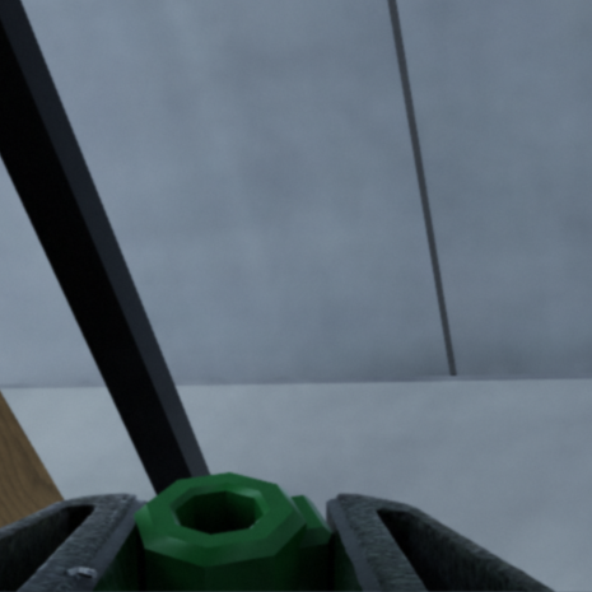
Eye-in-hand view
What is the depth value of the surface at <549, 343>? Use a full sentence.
The distance from the camera to the surface at <549, 343> comes out to 50.4 centimetres.
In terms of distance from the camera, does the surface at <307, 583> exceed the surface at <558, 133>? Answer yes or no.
No
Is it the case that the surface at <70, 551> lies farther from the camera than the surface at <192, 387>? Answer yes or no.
No
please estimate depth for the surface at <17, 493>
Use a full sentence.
The depth of the surface at <17, 493> is 28.0 centimetres.
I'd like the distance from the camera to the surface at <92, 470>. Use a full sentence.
From where the picture was taken, the surface at <92, 470> is about 53.2 centimetres away.
